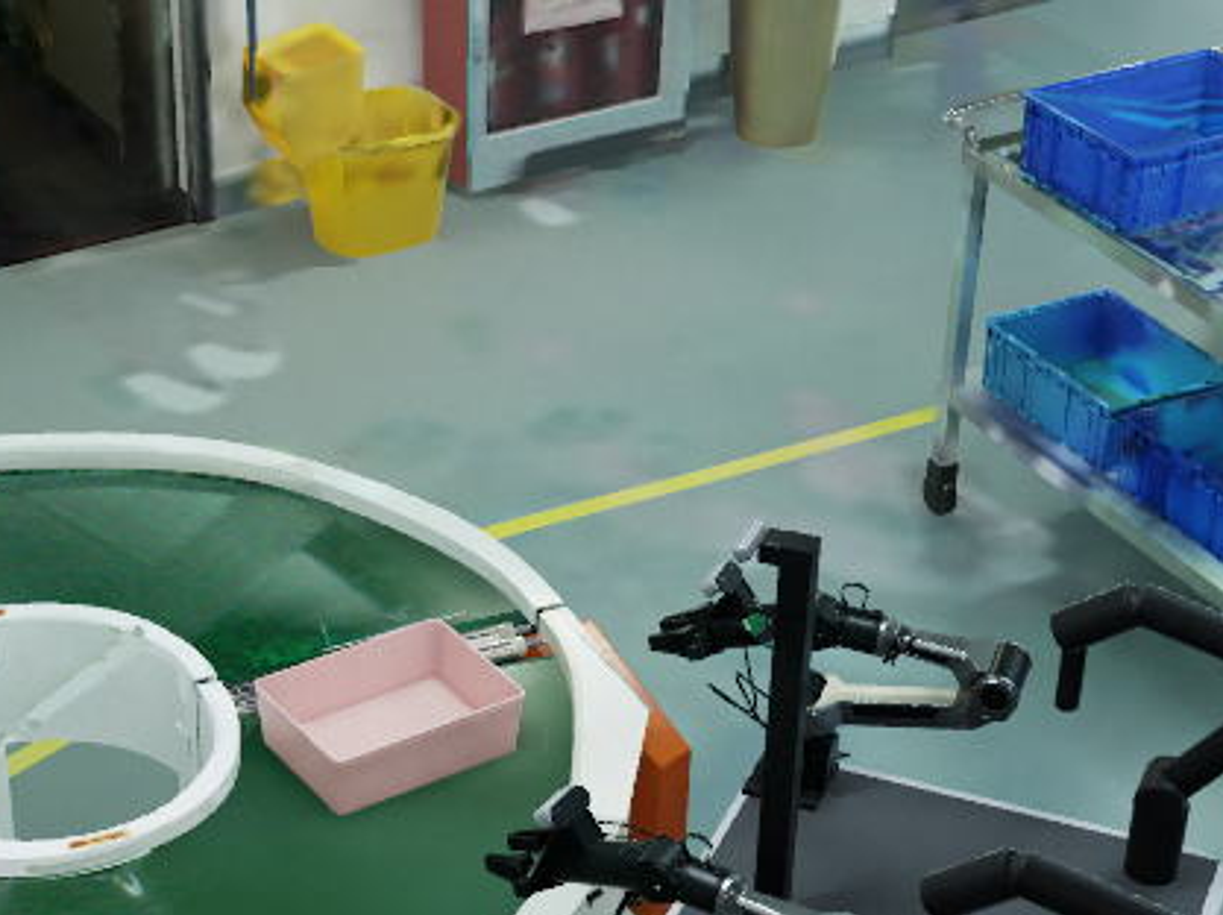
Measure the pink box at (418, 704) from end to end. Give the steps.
Real size ≈ 33.4 cm
Edges: (279, 754), (504, 674)
Size in pixels = sqrt((504 - 279)^2 + (754 - 674)^2) = 239 px
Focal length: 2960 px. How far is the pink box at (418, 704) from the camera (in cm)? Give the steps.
Depth = focal length * real size / size in pixels = 2960 * 33.4 / 239 = 413.7 cm
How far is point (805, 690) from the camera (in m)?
3.664
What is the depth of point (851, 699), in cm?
399.5
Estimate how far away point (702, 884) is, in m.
3.456
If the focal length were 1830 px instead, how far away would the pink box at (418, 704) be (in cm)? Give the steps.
Depth = focal length * real size / size in pixels = 1830 * 33.4 / 239 = 255.7 cm
